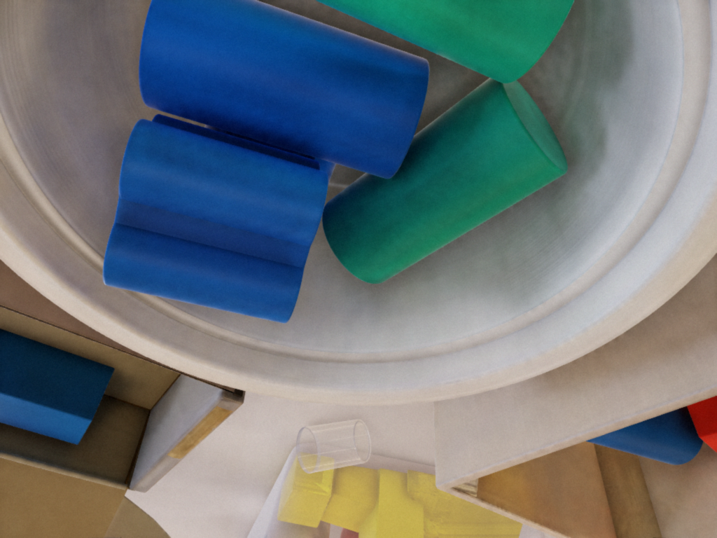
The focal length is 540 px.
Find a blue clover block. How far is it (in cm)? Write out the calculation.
Position in the image: (252, 200)
Endpoints: (119, 196), (314, 238)
Size in pixels = sqrt((314 - 119)^2 + (238 - 196)^2) = 199 px
Real size: about 3.9 cm
Distance from the camera = focal length * real size / size in pixels = 540 * 3.9 / 199 = 10.6 cm
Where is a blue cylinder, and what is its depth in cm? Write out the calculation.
Position in the image: (330, 85)
Endpoints: (142, 35), (419, 119)
Size in pixels = sqrt((419 - 142)^2 + (119 - 35)^2) = 289 px
Real size: about 5.9 cm
Distance from the camera = focal length * real size / size in pixels = 540 * 5.9 / 289 = 11.0 cm
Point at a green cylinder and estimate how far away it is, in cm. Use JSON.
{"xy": [454, 168], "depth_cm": 12.6}
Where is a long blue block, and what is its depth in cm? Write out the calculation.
Position in the image: (30, 391)
Endpoints: (29, 430), (57, 348)
Size in pixels = sqrt((57 - 29)^2 + (430 - 348)^2) = 87 px
Real size: about 4.0 cm
Distance from the camera = focal length * real size / size in pixels = 540 * 4.0 / 87 = 24.8 cm
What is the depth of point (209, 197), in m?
0.105
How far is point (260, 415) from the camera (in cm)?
29.6
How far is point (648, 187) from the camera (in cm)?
10.8
